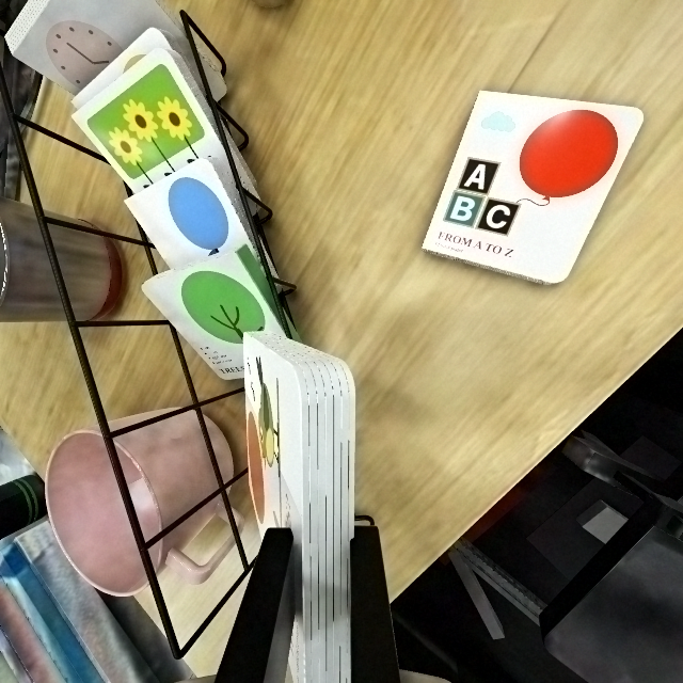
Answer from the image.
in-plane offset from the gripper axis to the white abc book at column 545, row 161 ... 5.0 inches right, 6.1 inches up
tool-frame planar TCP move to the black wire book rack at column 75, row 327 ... 5.9 inches left, 2.2 inches up
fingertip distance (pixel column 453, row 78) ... 10.9 inches
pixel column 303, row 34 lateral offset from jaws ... 1.0 inches left
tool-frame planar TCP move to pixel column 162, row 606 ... 3.8 inches left, 4.0 inches down
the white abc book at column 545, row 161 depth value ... 6.3 inches
